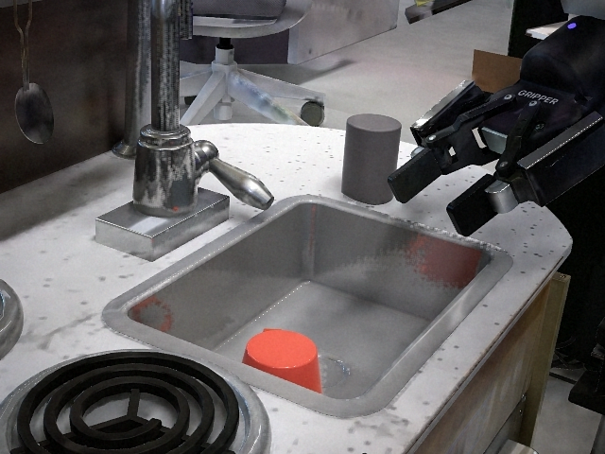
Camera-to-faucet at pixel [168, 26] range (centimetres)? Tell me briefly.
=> Maybe 60.3 cm.
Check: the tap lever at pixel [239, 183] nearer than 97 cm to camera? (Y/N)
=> Y
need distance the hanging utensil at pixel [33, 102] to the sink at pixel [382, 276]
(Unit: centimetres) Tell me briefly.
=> Straight line: 28.5 cm.
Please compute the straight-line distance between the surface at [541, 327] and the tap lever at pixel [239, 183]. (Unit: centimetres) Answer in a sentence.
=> They're about 24.2 cm apart.
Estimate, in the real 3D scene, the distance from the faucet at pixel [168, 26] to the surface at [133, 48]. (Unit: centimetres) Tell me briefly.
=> Around 16.5 cm, point to point.
